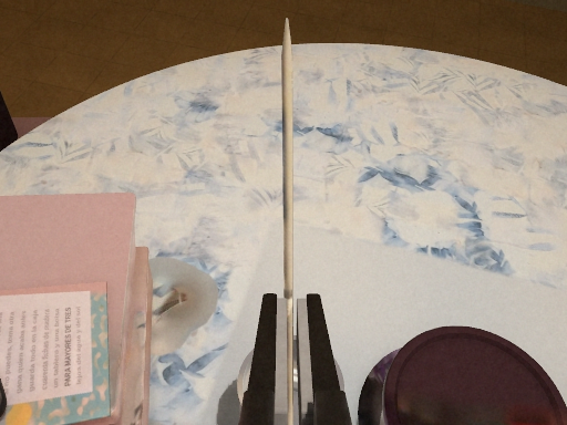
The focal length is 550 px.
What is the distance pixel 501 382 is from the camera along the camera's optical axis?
0.454 meters

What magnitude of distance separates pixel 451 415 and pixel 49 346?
31.3 centimetres

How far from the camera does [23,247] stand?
45.7cm

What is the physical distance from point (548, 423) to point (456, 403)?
7.3 centimetres

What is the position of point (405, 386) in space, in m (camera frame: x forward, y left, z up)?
(0.446, -0.100, -0.142)

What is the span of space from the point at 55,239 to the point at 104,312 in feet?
0.291

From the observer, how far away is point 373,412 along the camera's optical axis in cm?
50.9

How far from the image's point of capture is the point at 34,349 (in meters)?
0.399

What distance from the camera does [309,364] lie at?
143 mm

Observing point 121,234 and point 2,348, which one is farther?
point 121,234

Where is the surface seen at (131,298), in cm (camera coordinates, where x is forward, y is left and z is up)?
(50.3, 14.0, -7.9)

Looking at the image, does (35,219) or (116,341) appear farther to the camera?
(35,219)

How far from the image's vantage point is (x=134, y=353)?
18.56 inches

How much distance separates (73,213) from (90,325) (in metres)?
0.118

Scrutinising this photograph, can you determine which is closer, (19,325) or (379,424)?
(19,325)

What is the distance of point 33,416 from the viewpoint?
368mm

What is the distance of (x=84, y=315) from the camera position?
418mm
